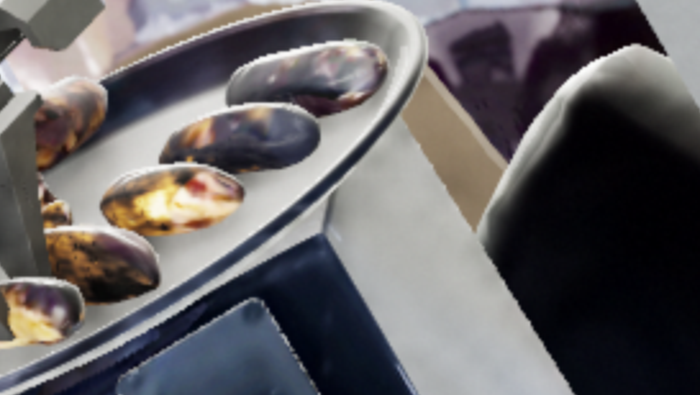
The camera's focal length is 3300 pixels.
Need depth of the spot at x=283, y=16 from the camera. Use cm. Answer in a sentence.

From the lens, the spot at x=283, y=16 is about 140 cm away.

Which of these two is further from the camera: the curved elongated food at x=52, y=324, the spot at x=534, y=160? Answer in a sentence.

Ranking the curved elongated food at x=52, y=324 and the spot at x=534, y=160 by depth, the farther comes out as the spot at x=534, y=160.

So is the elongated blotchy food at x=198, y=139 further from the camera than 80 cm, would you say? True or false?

true

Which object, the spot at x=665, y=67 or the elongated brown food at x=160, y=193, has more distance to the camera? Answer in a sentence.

Between the spot at x=665, y=67 and the elongated brown food at x=160, y=193, the greater distance from the camera belongs to the spot at x=665, y=67.

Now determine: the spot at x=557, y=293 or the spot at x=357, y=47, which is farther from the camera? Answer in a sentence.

Ranking the spot at x=557, y=293 and the spot at x=357, y=47 by depth, the farther comes out as the spot at x=557, y=293.

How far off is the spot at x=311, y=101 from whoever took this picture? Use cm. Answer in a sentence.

The spot at x=311, y=101 sits 129 cm from the camera.

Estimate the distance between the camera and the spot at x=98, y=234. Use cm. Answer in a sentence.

The z-distance from the camera to the spot at x=98, y=234 is 123 cm.

